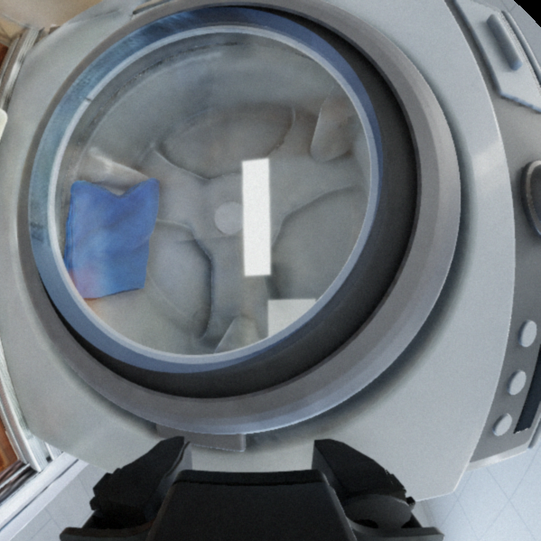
L/R of the spot at (26, 253) w.r.t. gripper = left
the spot at (26, 253) forward distance from tips along the gripper's pointing direction (m) = 0.016
three-part gripper move to the spot at (27, 352) (m; count right and up and forward as positive) = (-0.162, +0.028, +0.042)
fingertip-to-spot at (265, 470) distance (m) = 0.032
